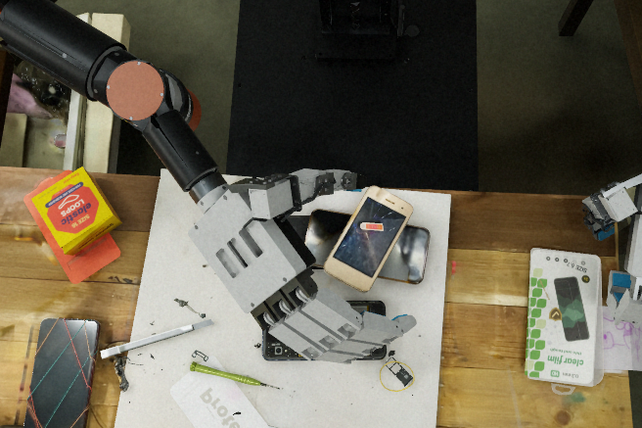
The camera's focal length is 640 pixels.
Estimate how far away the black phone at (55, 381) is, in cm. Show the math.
Actual span ≈ 8.2 cm
Opposite edges: (31, 378), (92, 387)
Span in the image = √((92 - 31)² + (387 - 378)²) = 62 px
Depth = focal length × actual span / span in the image = 640 × 8.2 / 62 = 84.6 cm
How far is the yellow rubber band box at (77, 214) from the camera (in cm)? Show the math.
Actual span ≈ 9.1 cm
Opposite edges: (57, 182), (94, 240)
Span in the image = √((94 - 57)² + (240 - 182)²) = 69 px
Depth = focal length × actual span / span in the image = 640 × 9.1 / 69 = 84.4 cm
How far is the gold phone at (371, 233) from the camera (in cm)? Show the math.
Actual span ≈ 13.7 cm
Opposite edges: (343, 284), (393, 194)
Span in the image = √((393 - 343)² + (284 - 194)²) = 103 px
Depth = focal length × actual span / span in the image = 640 × 13.7 / 103 = 85.1 cm
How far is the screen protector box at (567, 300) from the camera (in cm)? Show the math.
Actual span ≈ 17.3 cm
Opposite edges: (563, 382), (570, 251)
Span in the image = √((570 - 563)² + (382 - 251)²) = 131 px
Depth = focal length × actual span / span in the image = 640 × 17.3 / 131 = 84.5 cm
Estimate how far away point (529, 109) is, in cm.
172.7
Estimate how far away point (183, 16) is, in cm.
181.8
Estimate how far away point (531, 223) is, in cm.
88.0
